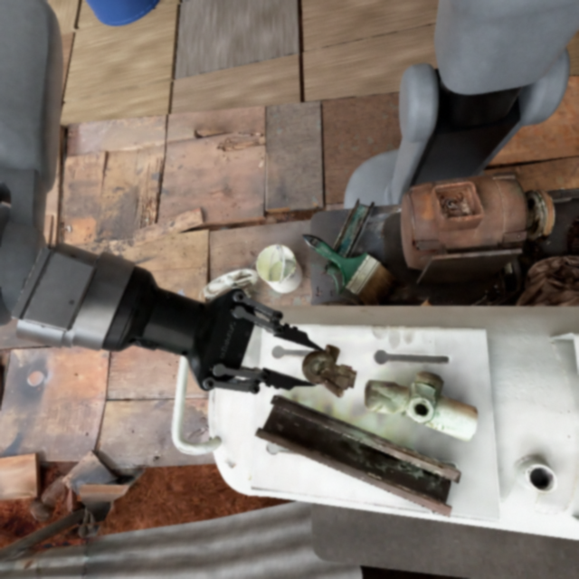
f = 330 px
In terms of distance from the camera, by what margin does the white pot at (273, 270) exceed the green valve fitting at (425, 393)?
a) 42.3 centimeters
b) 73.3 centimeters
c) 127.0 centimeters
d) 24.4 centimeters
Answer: c
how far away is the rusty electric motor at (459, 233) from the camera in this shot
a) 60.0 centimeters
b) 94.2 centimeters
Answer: a
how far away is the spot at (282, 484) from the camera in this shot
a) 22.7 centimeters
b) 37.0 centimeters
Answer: b
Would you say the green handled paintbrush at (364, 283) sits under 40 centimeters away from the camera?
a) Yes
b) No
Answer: b
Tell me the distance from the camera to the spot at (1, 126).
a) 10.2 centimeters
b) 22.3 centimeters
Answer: b
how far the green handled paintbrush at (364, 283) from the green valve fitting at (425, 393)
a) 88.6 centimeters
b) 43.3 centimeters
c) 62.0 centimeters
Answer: b
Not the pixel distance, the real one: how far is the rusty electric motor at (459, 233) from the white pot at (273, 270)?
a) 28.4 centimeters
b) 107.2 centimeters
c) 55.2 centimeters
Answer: b
